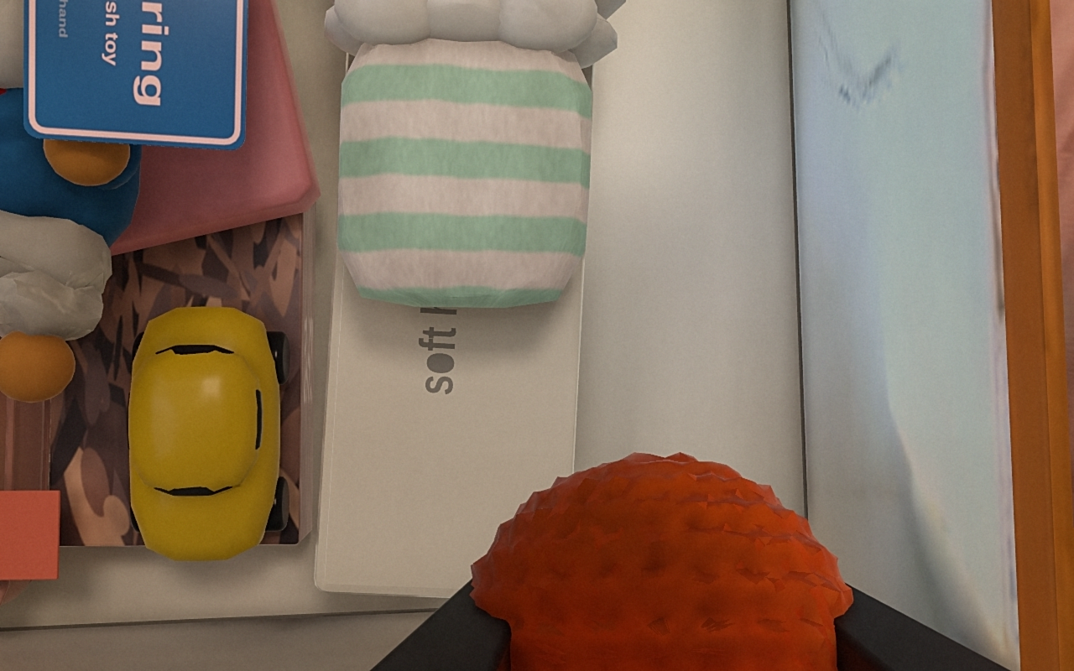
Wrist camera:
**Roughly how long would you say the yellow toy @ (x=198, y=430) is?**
53 mm

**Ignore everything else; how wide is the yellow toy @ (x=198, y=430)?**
30 mm

